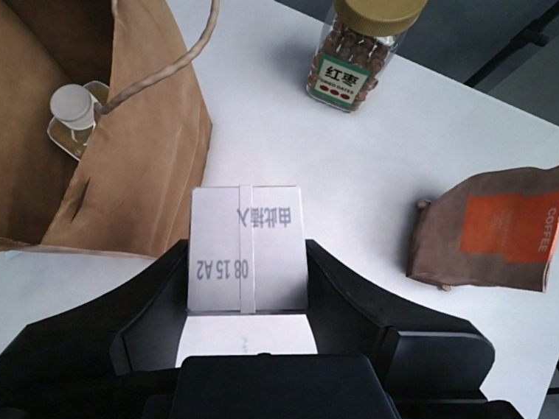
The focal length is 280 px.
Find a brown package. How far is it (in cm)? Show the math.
Location: (480, 251)
Endpoints: (490, 287), (492, 171)
Apparent size = sqrt((492 - 490)^2 + (287 - 171)^2) = 116 px
True size ≈ 12.3 cm
Depth = focal length * true size / apparent size = 280 * 12.3 / 116 = 29.7 cm
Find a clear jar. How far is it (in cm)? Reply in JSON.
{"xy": [346, 84], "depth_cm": 36.9}
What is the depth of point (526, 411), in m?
0.341
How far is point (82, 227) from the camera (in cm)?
15.4
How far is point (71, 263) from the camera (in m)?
0.394
